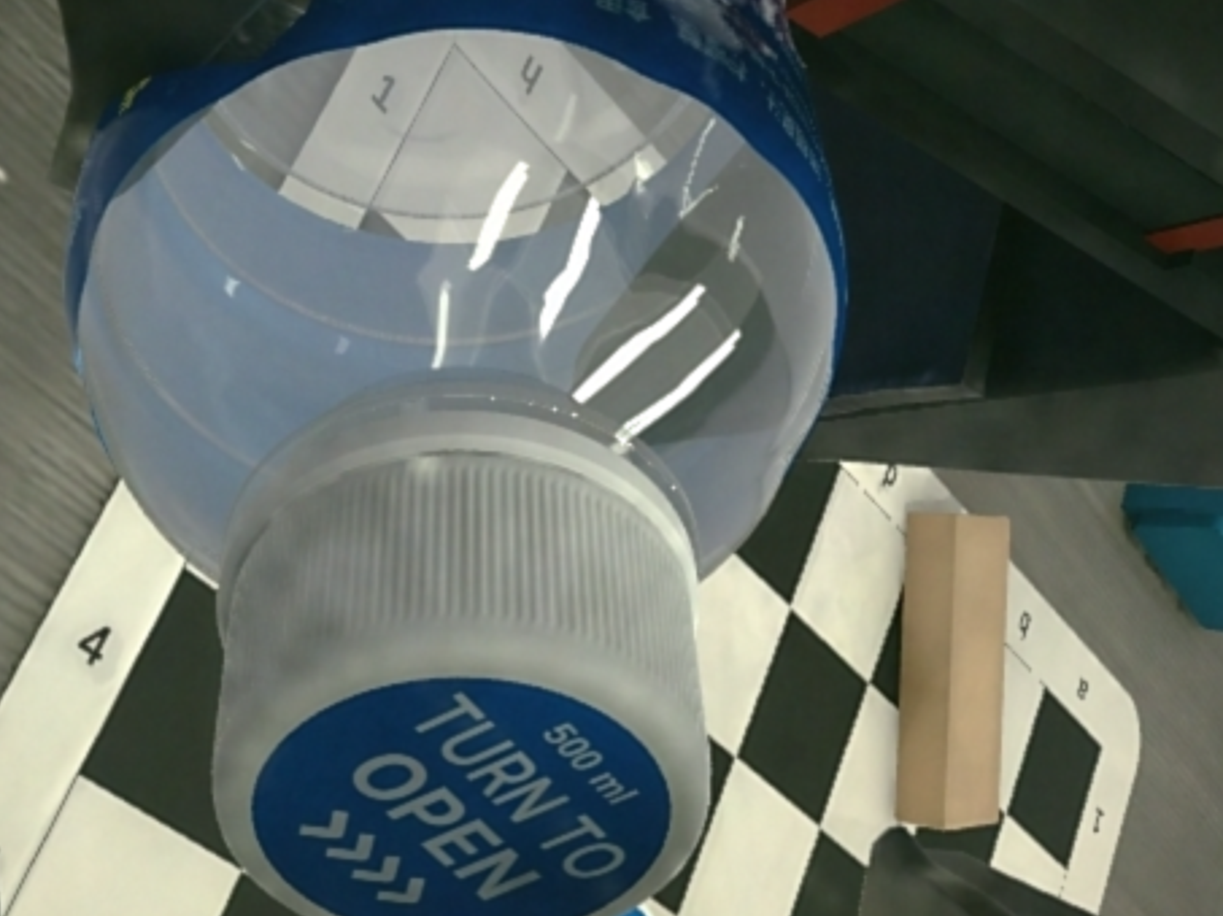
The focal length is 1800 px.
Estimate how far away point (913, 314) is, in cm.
14.1
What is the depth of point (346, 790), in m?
0.105
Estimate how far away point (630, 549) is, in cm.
10.8
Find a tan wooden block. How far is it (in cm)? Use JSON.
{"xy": [948, 617], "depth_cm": 42.2}
